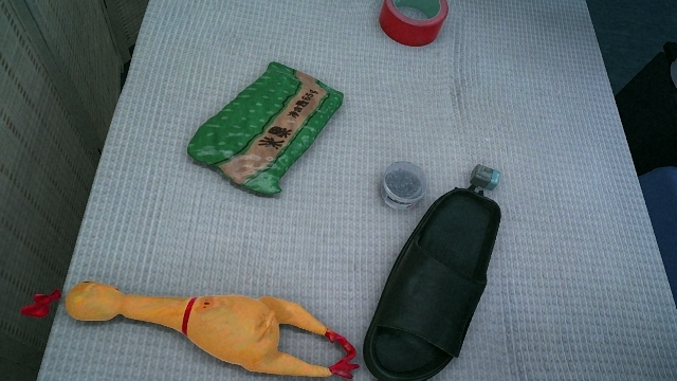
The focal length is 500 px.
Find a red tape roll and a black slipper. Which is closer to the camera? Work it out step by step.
Red tape roll: at (430, 26), depth: about 78.3 cm
Black slipper: at (399, 349), depth: about 56.8 cm
Depths: 56.8 < 78.3
Closer: black slipper
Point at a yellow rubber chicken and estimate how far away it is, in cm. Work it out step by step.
Position in the image: (236, 320)
Edge pixels: (68, 312), (351, 344)
Apparent size = sqrt((351 - 68)^2 + (344 - 312)^2) = 285 px
True size: about 30.0 cm
Distance = focal length * true size / apparent size = 500 * 30.0 / 285 = 52.6 cm
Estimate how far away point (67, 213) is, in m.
0.992
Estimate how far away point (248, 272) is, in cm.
60.0
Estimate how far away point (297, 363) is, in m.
0.533
